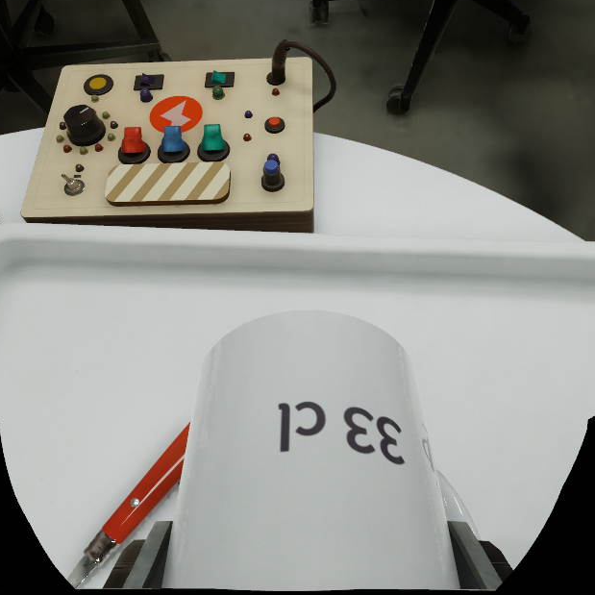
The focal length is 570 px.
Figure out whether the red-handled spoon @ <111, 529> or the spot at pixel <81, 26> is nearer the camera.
The red-handled spoon @ <111, 529> is closer to the camera.

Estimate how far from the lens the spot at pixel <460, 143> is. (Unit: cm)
Somewhere near 143 centimeters.

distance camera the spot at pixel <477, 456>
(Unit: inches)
The spot at pixel <477, 456> sits about 12 inches away.

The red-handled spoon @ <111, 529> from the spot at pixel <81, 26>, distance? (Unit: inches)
Somewhere around 70 inches.

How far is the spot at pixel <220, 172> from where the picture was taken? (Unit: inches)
Depth: 15 inches.

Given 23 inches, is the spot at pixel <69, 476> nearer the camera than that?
Yes.

